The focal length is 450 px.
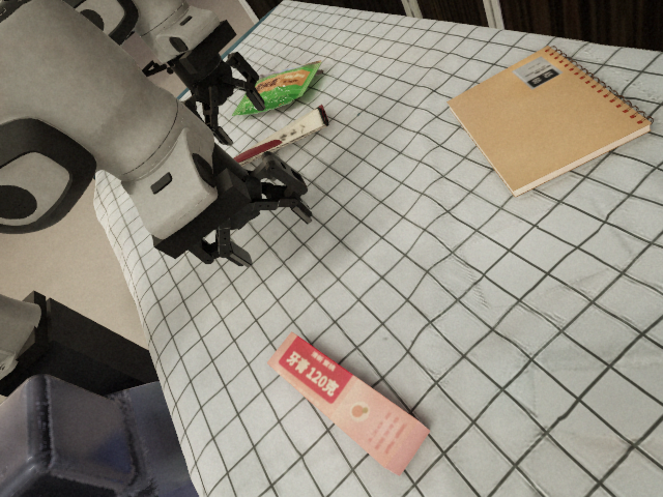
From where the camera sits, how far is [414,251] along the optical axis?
1.762 feet

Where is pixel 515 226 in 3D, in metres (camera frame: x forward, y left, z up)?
(0.493, -0.199, 0.024)

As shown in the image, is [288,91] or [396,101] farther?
[288,91]

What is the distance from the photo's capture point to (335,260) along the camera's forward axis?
59.6 cm

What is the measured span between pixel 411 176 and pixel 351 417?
1.084 feet

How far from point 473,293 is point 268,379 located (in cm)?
25.4

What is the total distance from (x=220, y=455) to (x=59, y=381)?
1.387 ft

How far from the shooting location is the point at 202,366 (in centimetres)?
60.0

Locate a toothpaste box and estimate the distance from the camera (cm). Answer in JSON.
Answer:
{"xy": [312, 379], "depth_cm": 46.7}

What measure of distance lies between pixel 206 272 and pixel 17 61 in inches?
17.87

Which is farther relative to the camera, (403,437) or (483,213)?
(483,213)

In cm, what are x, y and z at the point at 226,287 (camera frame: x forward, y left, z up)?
(67.3, 15.5, -5.7)

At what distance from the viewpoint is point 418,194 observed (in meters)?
0.585

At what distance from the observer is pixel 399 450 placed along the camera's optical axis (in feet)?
1.268

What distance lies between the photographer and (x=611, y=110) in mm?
503

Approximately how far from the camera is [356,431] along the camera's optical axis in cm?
41.2

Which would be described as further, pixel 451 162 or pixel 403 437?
pixel 451 162

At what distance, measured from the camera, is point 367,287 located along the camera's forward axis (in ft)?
1.781

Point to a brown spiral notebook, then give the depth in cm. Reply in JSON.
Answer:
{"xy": [535, 145], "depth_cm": 52.7}
